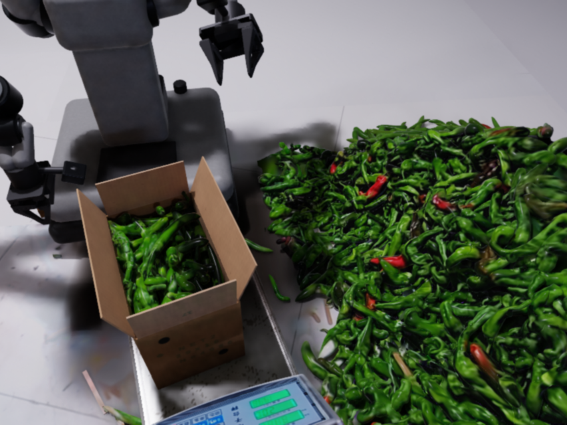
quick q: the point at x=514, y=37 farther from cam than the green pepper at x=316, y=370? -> Yes
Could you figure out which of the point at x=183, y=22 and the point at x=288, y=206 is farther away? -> point at x=183, y=22
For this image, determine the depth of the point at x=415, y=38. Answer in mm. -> 2036
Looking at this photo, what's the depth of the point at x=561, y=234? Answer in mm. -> 907
